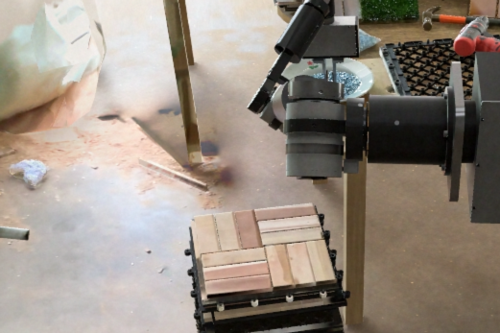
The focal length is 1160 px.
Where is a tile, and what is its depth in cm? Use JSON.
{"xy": [311, 268], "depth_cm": 254.3}
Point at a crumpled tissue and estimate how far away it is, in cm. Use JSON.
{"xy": [28, 171], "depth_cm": 375.6}
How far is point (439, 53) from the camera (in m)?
2.81
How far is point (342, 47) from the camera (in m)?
2.61
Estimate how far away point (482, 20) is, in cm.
285.0
